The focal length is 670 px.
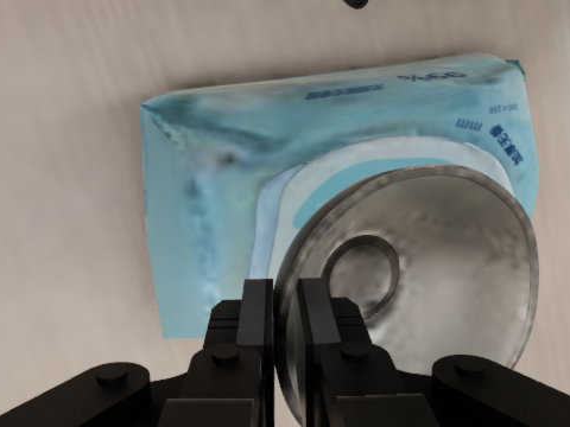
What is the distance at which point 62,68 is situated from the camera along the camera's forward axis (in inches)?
10.51

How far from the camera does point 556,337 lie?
373 mm

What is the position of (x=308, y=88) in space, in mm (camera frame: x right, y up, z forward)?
(9, 50, 265)

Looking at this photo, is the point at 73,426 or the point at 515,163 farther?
the point at 515,163

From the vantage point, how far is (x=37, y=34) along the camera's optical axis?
0.858 ft

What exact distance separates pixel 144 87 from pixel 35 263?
8.9cm

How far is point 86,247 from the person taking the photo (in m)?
0.287

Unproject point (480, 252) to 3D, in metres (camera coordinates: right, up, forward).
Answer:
(0.051, -0.010, 0.176)

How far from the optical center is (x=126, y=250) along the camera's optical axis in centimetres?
29.3

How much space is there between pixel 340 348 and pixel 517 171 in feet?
0.595

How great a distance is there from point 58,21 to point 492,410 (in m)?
0.229

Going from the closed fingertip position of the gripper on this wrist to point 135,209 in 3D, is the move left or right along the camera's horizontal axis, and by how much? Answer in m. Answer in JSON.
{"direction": "left", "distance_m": 0.065}

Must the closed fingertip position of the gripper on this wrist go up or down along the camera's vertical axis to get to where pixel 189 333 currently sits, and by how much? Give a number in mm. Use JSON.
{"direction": "down", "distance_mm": 21}

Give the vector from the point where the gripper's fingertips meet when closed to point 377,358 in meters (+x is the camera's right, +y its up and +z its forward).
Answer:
(0.015, 0.002, -0.039)

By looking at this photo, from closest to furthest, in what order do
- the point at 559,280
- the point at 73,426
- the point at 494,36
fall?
the point at 73,426
the point at 494,36
the point at 559,280

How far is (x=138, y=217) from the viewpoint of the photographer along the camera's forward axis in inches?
11.44

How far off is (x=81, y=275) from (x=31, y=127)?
0.067 metres

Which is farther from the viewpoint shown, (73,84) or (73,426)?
(73,84)

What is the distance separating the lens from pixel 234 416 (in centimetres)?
8.8

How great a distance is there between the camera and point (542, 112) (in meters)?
0.335

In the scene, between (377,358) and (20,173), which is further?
(20,173)

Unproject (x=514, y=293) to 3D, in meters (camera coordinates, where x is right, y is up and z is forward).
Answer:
(0.059, -0.021, 0.173)

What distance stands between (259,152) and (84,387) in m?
0.146

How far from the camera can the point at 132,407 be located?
0.340 feet

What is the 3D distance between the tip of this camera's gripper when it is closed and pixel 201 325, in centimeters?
11.0

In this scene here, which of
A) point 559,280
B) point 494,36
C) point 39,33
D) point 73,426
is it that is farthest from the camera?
point 559,280

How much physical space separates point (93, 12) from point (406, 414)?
227 millimetres
